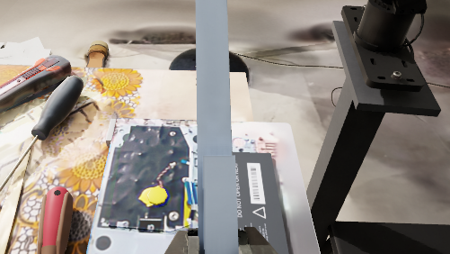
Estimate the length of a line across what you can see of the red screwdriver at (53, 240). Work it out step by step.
Actual size ≈ 2.6 cm
Opposite edges: (37, 238), (67, 242)
Size in the image = √((67 - 37)² + (242 - 238)²) = 30 px
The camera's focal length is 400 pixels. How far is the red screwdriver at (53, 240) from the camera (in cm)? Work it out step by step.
Distance from the camera = focal length × actual size / size in the image = 400 × 2.6 / 30 = 34.7 cm
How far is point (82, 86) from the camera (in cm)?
52.2
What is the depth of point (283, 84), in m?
2.013
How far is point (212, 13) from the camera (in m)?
0.105
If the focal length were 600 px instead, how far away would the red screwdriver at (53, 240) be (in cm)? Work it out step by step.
Distance from the camera = focal length × actual size / size in the image = 600 × 2.6 / 30 = 52.0 cm
